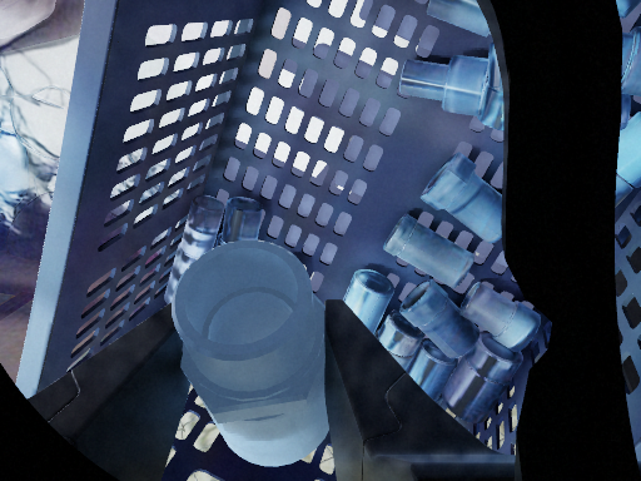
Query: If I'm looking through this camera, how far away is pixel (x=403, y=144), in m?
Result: Maybe 0.388 m.
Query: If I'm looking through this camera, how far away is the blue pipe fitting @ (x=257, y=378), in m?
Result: Maybe 0.100 m.
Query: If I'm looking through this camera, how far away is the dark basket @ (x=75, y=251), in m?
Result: Maybe 0.287 m.
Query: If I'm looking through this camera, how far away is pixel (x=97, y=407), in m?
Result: Maybe 0.079 m.
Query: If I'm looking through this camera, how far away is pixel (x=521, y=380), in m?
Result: Maybe 0.398 m.
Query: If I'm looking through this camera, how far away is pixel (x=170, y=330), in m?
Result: Maybe 0.104 m.
